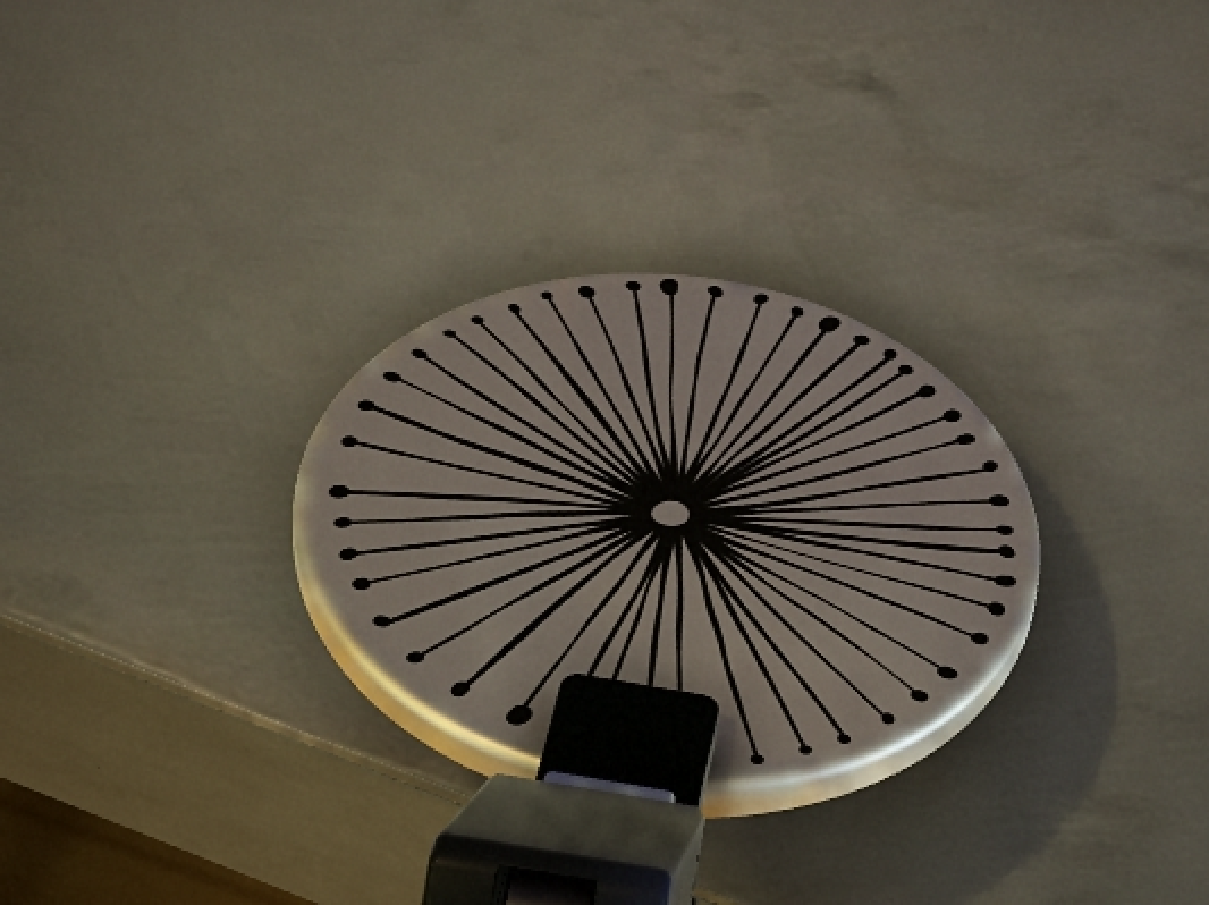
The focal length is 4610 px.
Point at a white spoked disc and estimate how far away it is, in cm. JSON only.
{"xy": [865, 577], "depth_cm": 63.6}
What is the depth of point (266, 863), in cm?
73.7
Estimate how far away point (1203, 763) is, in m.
0.667
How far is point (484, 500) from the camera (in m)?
0.640
